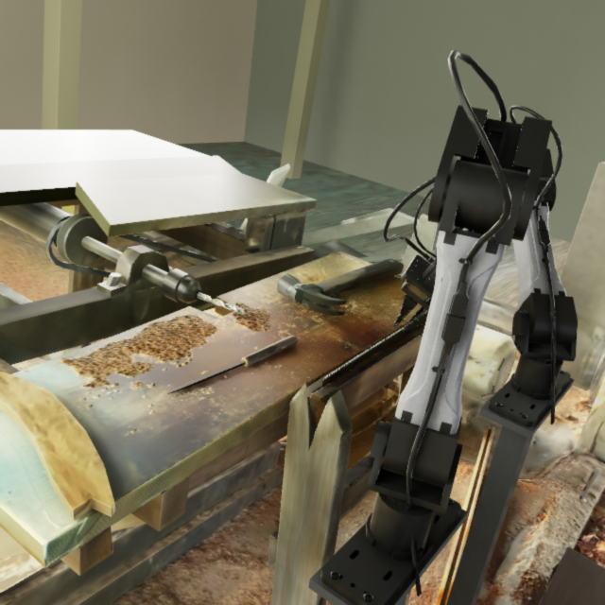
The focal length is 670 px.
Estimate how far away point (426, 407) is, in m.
0.653
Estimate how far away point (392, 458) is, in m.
0.677
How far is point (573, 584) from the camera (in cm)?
116.8
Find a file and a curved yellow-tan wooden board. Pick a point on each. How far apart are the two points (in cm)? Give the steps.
File: at (286, 340), depth ≈ 111.2 cm
Curved yellow-tan wooden board: at (81, 484), depth ≈ 74.9 cm
Offset in the image plane ≈ 26.2 cm
Depth offset = 111.2 - 74.9 = 36.3 cm
Total distance = sqrt(offset in the image plane^2 + depth offset^2) = sqrt(26.2^2 + 36.3^2) = 44.8 cm
